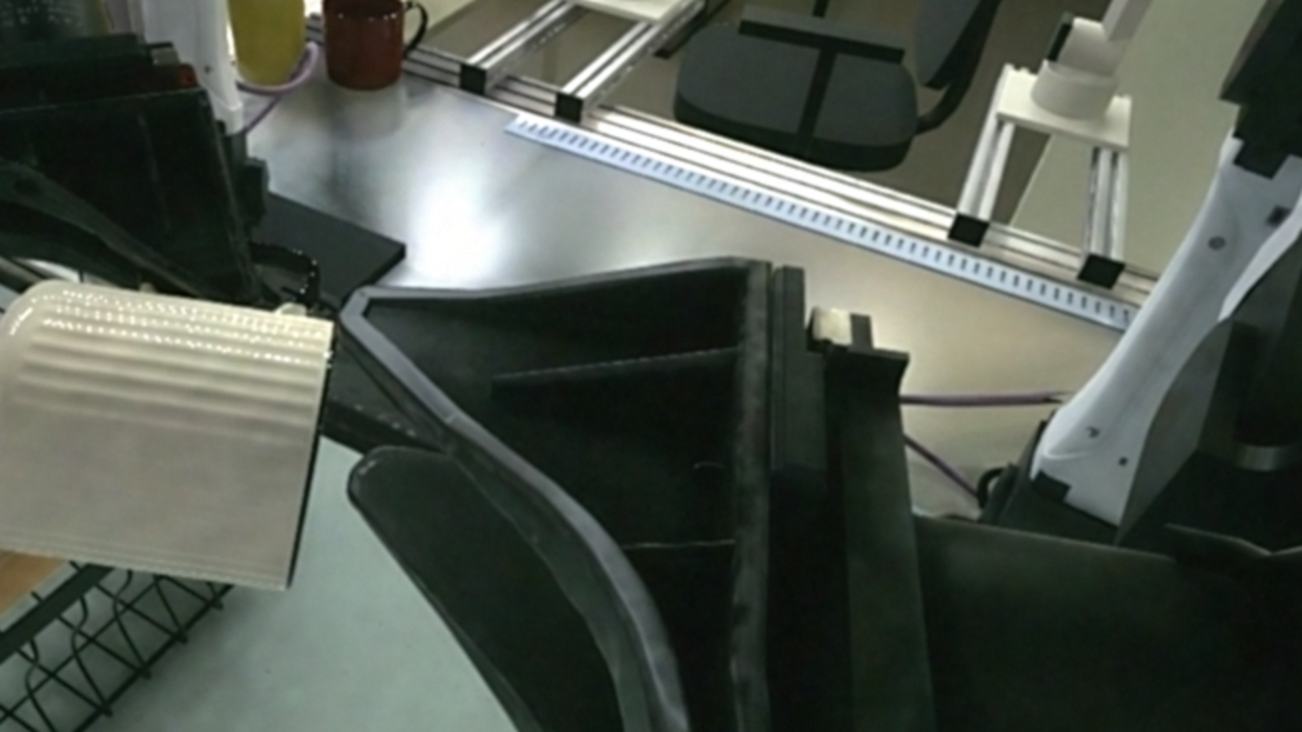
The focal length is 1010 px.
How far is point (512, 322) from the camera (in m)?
0.19
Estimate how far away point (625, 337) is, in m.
0.19
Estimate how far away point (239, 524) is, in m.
0.29
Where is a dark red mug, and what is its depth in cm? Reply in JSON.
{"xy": [354, 64], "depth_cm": 109.0}
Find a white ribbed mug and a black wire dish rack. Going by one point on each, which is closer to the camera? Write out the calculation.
White ribbed mug: pixel (84, 389), depth ≈ 28.4 cm
Black wire dish rack: pixel (19, 574), depth ≈ 37.1 cm
Comparison: 28.4 < 37.1
Answer: white ribbed mug
